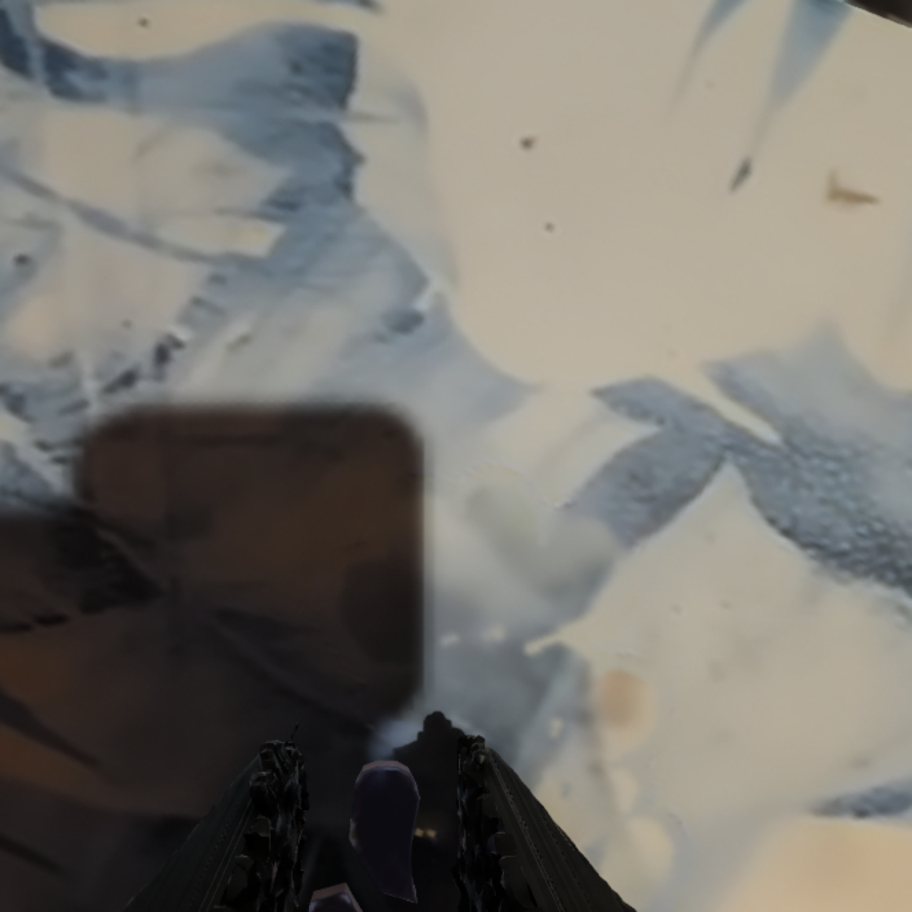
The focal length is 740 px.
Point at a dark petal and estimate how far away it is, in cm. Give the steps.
Pixel: (374, 797)
Edge pixels: (382, 891), (386, 761)
Size in pixels = sqrt((386 - 382)^2 + (891 - 761)^2) = 130 px
Real size ≈ 1.8 cm
Distance from the camera = focal length * real size / size in pixels = 740 * 1.8 / 130 = 10.2 cm
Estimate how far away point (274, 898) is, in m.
0.076
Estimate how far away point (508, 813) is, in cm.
7.5
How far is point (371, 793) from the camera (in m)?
0.101
